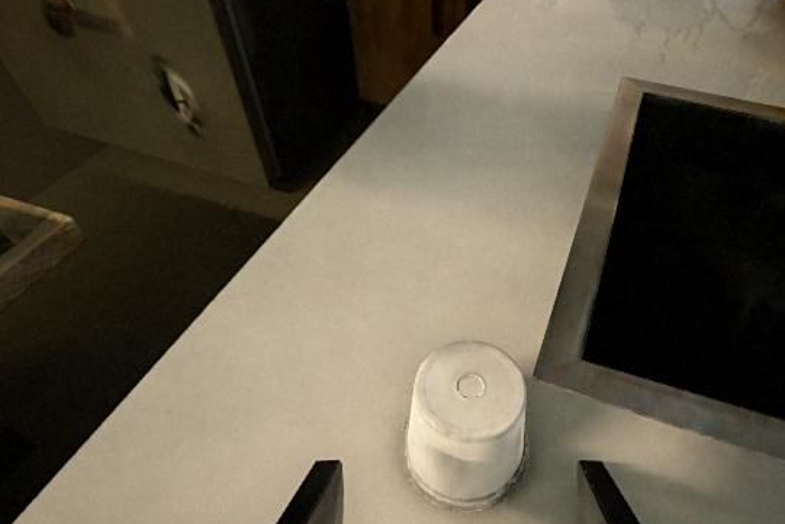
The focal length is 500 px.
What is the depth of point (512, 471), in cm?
17.9
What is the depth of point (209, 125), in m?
1.437
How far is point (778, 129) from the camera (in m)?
0.365
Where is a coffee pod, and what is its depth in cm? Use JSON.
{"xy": [466, 411], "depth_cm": 15.5}
